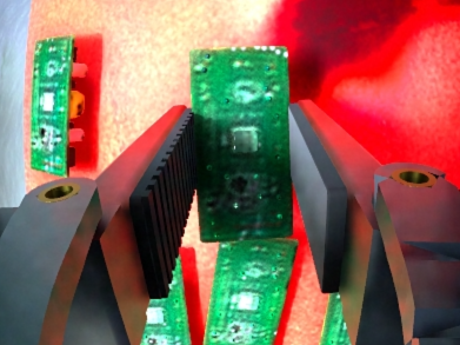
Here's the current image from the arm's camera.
Q1. How far should the jaws open to grab the green circuit board at (238,179)? Roughly is fine. Spell it out.
A1. three centimetres

Q2. What's the overall length of the green circuit board at (238,179)? Roughly is fine. Spell it out.
A2. six centimetres

Q3. Where along the depth axis is the green circuit board at (238,179), counting from the camera? Roughly is fine. Spell it out.
A3. eleven centimetres

